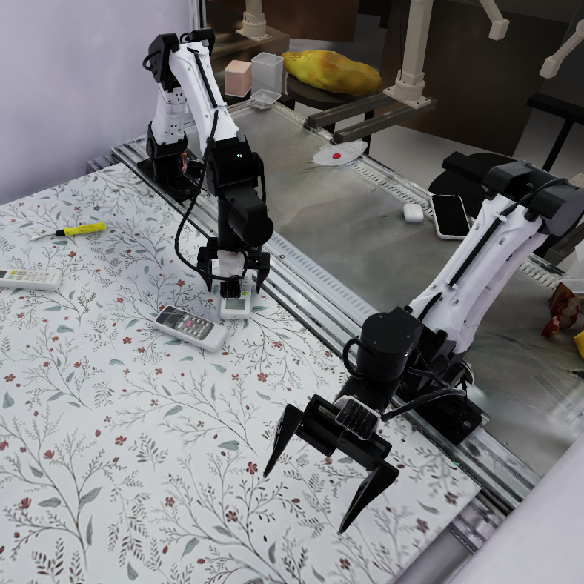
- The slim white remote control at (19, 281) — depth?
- 0.945 m.
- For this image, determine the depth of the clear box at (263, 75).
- 1.472 m.
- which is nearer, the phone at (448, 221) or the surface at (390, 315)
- The surface at (390, 315).
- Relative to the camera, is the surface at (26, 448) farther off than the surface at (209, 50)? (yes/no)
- No.
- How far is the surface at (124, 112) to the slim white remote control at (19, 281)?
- 0.579 m.
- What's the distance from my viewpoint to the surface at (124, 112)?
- 1.296 m.
